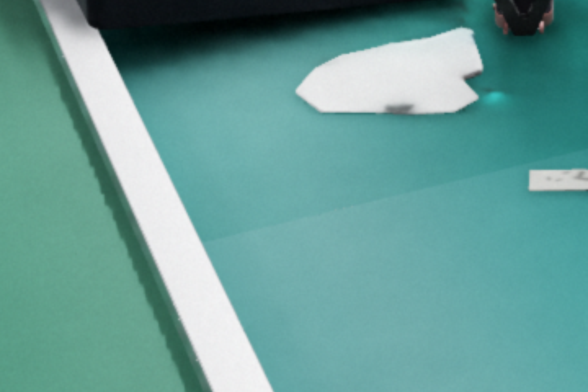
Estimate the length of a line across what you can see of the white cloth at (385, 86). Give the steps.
Real size ≈ 12.0 cm
Endpoints: (308, 104), (481, 64)
Apparent size = √((481 − 308)² + (104 − 64)²) = 178 px
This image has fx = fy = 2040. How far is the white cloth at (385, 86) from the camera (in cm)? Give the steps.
Distance = focal length × real size ÷ apparent size = 2040 × 12.0 ÷ 178 = 137.5 cm
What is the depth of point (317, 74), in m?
1.37
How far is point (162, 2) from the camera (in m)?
1.39
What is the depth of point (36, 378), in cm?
110.6
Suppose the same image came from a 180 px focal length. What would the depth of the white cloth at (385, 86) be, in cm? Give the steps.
Distance = focal length × real size ÷ apparent size = 180 × 12.0 ÷ 178 = 12.1 cm
